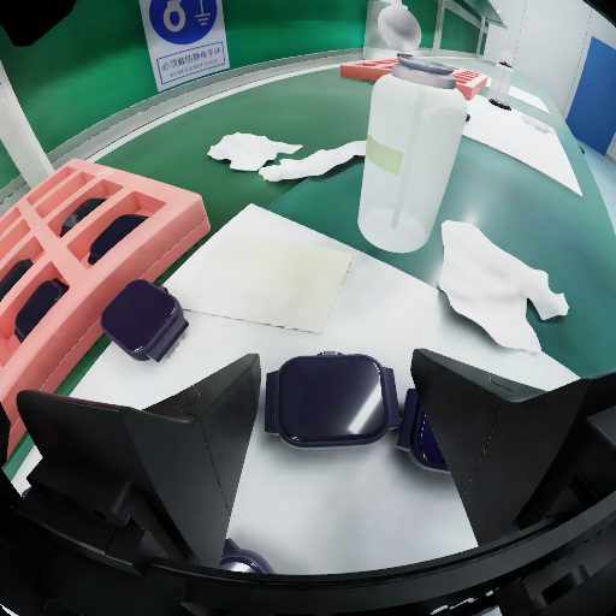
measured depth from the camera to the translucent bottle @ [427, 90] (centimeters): 10.8
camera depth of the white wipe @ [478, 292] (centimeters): 17.3
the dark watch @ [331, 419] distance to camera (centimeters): 11.9
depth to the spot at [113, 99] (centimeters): 37.7
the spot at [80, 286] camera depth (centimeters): 16.0
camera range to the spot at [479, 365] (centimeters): 14.4
